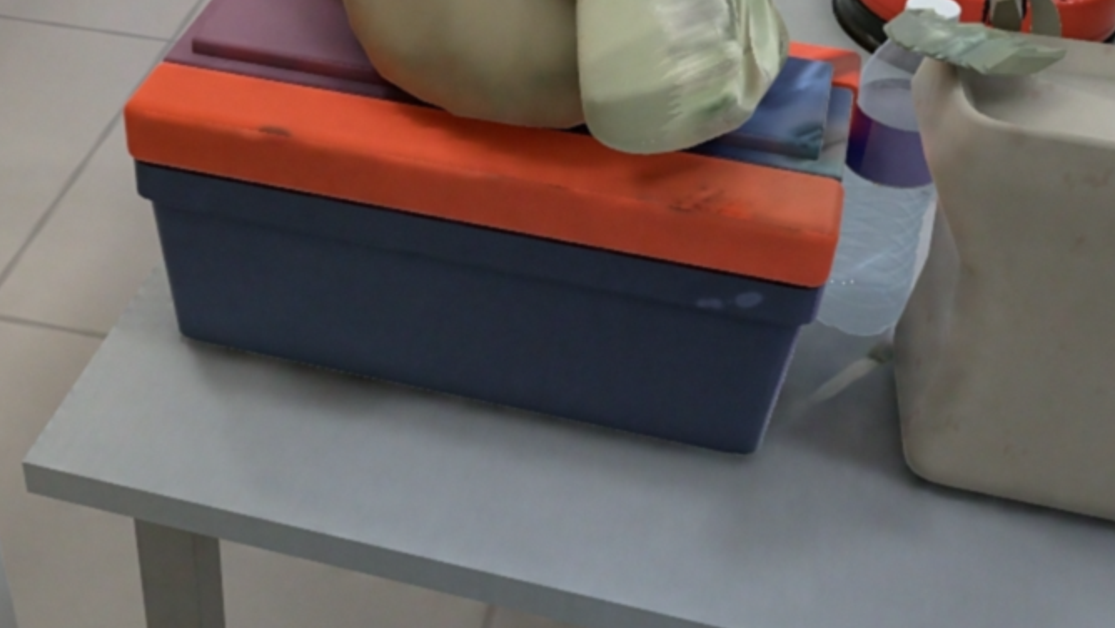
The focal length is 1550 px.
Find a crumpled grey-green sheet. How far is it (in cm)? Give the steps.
Position in the image: (922, 40)
Endpoints: (891, 20), (1044, 68)
Size in pixels = √((1044 - 891)² + (68 - 20)²) = 160 px
Actual size ≈ 7.9 cm
Depth = focal length · actual size / size in pixels = 1550 · 7.9 / 160 = 76.5 cm
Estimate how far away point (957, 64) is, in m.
0.777
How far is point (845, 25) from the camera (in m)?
1.315
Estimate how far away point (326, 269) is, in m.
0.903
